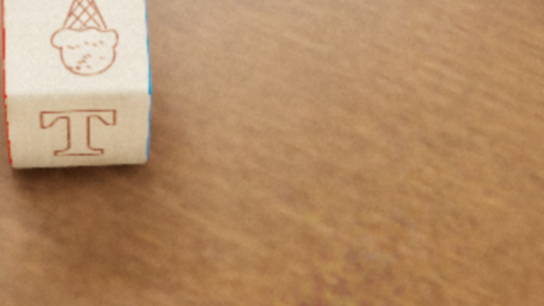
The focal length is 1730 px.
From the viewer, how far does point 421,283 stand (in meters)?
0.369

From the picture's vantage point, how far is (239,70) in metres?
0.392

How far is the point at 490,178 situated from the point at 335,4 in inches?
2.21

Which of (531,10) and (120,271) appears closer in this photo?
(120,271)

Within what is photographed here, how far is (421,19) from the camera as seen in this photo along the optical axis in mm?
403

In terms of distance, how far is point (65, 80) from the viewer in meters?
0.351

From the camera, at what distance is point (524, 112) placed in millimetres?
392

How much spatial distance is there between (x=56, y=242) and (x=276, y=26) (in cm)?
7.4

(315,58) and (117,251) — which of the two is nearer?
(117,251)

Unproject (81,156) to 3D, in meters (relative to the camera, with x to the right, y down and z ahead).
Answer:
(-0.041, 0.001, 0.371)

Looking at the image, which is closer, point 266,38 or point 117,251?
point 117,251

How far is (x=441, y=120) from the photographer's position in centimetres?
38.9

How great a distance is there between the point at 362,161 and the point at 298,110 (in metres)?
0.019

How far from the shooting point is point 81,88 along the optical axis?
350mm

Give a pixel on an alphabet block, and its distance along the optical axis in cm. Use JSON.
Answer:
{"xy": [61, 109], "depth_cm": 35.3}

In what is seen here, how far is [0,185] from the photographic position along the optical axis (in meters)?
0.372

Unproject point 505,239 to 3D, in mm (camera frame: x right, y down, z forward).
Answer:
(51, 19, 376)

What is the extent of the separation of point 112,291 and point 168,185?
2.8cm
